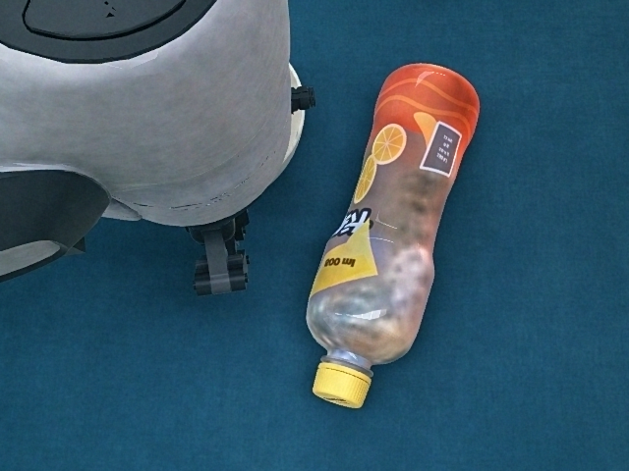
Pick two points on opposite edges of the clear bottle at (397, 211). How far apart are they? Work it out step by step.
True size ≈ 19.5 cm
Opposite edges: (346, 366), (445, 67)
Size in the image = √((445 - 346)² + (366 - 67)²) = 315 px
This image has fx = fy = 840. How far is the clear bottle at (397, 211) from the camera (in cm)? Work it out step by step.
Depth = focal length · true size / size in the image = 840 · 19.5 / 315 = 52.0 cm
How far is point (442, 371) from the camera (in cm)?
52.2
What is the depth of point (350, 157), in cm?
57.3
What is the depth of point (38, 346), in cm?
53.0
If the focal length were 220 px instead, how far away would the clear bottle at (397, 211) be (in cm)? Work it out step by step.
Depth = focal length · true size / size in the image = 220 · 19.5 / 315 = 13.6 cm
